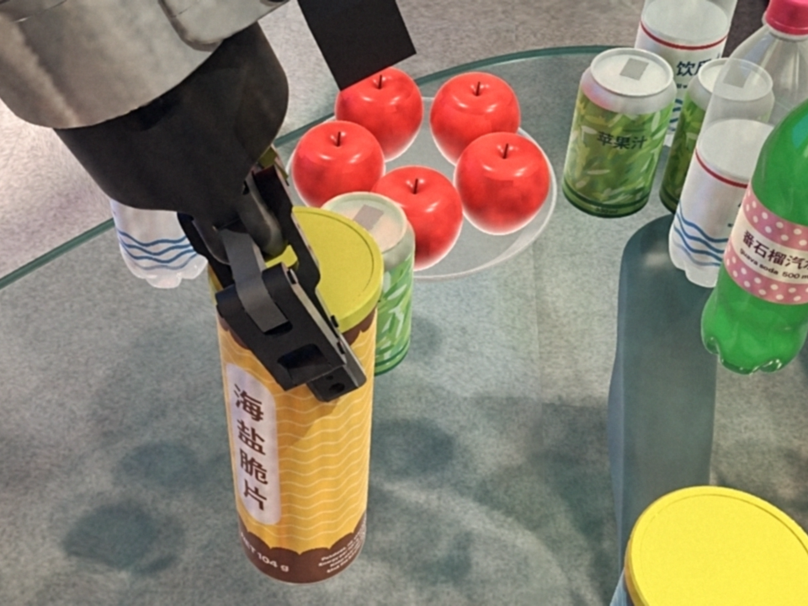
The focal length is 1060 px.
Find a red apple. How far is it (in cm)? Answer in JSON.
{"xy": [497, 203], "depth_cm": 73.9}
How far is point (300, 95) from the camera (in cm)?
155.0
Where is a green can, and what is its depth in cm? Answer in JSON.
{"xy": [630, 94], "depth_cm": 71.5}
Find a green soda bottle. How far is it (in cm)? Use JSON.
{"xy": [799, 268], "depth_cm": 60.8}
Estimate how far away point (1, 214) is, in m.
1.400
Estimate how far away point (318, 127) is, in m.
0.772
